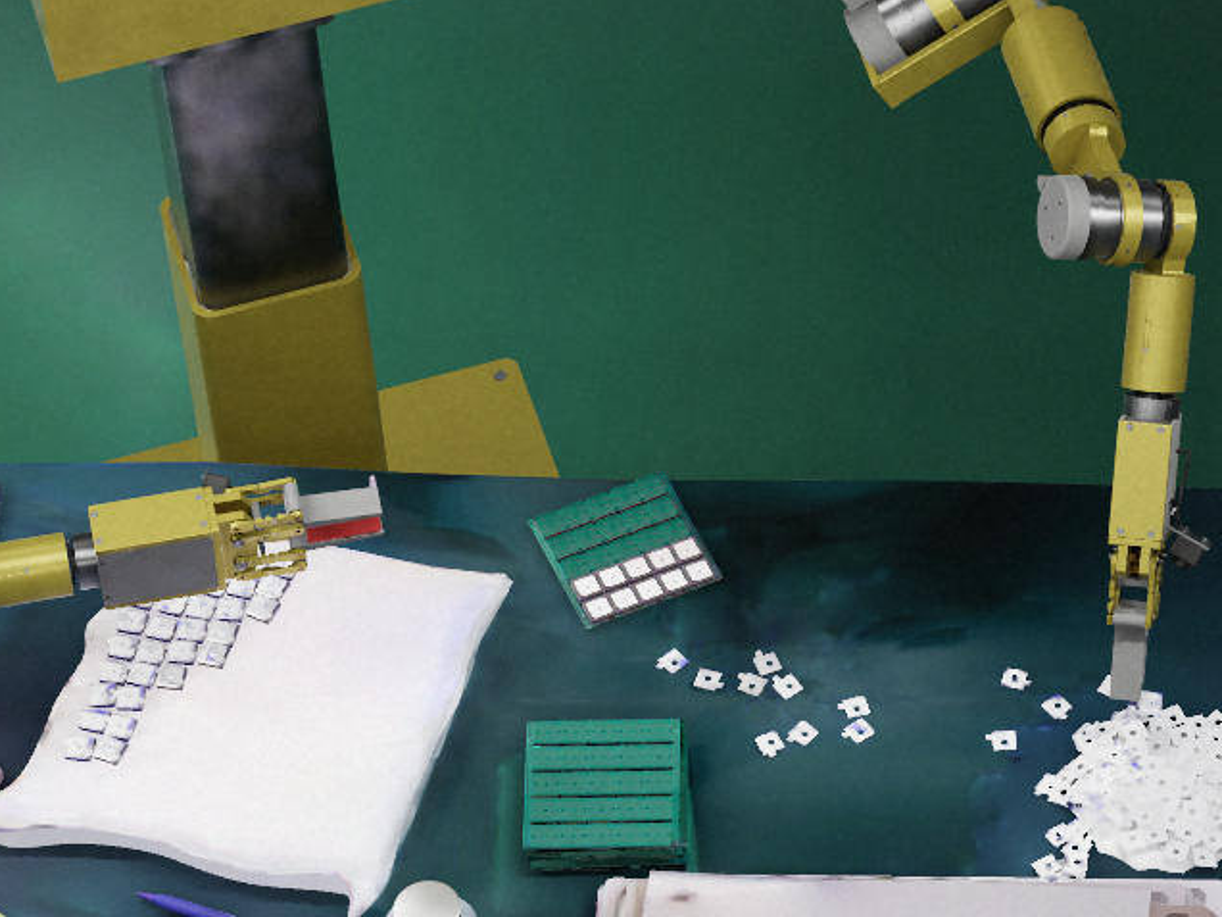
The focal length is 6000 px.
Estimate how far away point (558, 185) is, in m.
6.03
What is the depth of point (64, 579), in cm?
446.0
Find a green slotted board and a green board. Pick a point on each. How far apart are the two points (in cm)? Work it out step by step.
Green slotted board: pixel (656, 573), depth: about 471.8 cm
Green board: pixel (656, 791), depth: about 454.8 cm
Gap across the image: about 15.9 cm
Depth gap = 471.8 - 454.8 = 17.0 cm
Distance = sqrt(gap across the image^2 + depth gap^2) = sqrt(15.9^2 + 17.0^2) = 23.3 cm
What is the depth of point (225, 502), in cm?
445.6
